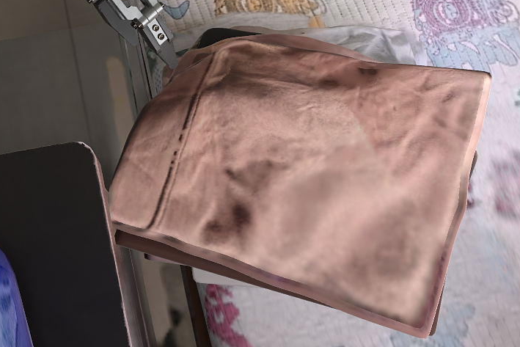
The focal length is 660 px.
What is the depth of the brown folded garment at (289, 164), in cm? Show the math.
Real span ≈ 34.6 cm
Edge pixels: (132, 125), (466, 208)
Apparent span = sqrt((466 - 132)^2 + (208 - 125)^2) = 344 px
Distance = focal length * real span / apparent span = 660 * 34.6 / 344 = 66.4 cm
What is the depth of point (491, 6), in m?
0.925
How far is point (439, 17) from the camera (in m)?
0.914
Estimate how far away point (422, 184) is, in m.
0.642
